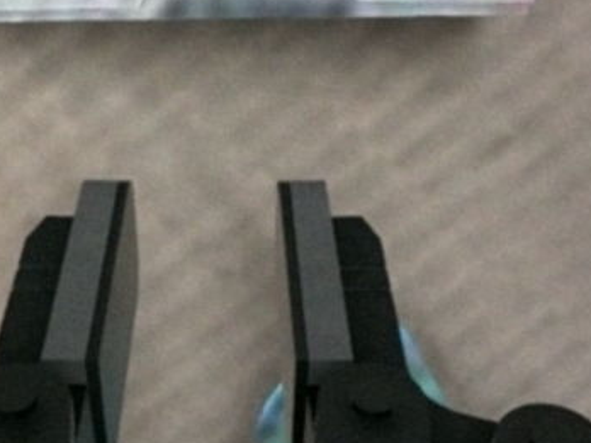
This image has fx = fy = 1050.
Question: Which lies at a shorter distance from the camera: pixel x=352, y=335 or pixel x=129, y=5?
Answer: The nearer one is pixel x=352, y=335.

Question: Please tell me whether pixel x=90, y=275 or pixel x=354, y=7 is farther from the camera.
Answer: It would be pixel x=354, y=7.

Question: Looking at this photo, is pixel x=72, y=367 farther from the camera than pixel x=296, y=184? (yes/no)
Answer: No

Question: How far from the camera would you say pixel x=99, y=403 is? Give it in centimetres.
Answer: Maybe 12.5cm.

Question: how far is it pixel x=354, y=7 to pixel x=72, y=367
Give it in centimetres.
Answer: My estimate is 7.9cm.

